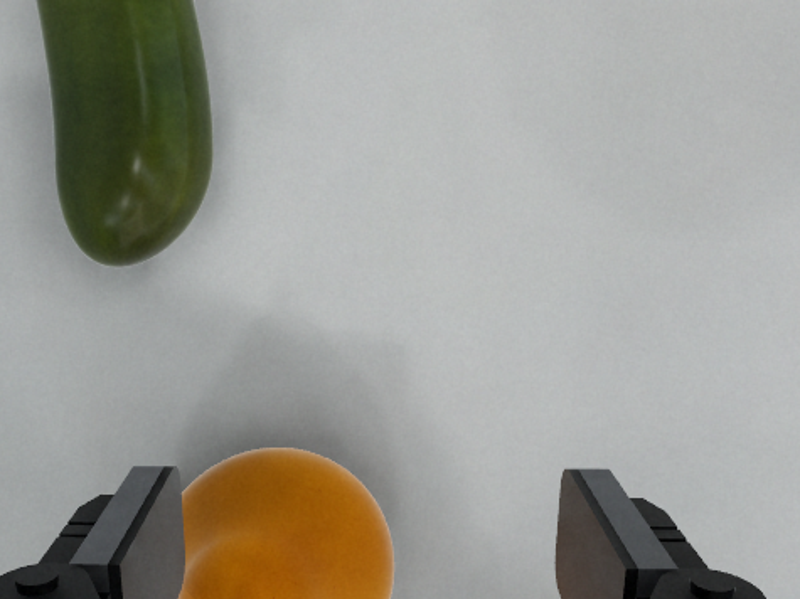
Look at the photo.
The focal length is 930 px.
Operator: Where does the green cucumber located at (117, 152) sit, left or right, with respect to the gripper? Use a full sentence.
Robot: To line up with the green cucumber located at (117, 152), the gripper must shift left.
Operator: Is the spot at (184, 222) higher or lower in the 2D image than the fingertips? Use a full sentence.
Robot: The spot at (184, 222) is higher in the 2D image.
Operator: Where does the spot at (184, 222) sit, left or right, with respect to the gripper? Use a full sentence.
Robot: To line up with the spot at (184, 222), the gripper must shift left.
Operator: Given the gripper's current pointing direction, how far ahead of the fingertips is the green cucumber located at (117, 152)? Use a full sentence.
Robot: The along-axis distance from the fingertips to the green cucumber located at (117, 152) works out to 100 millimetres.
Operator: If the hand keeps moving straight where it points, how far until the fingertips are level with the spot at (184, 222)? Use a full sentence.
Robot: Along where the gripper points, the separation between its tips and the spot at (184, 222) is 114 millimetres.
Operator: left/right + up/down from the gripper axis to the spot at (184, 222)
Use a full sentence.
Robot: The in-plane displacement from the gripper axis to the spot at (184, 222) amounts to 50 millimetres to the left and 35 millimetres up.
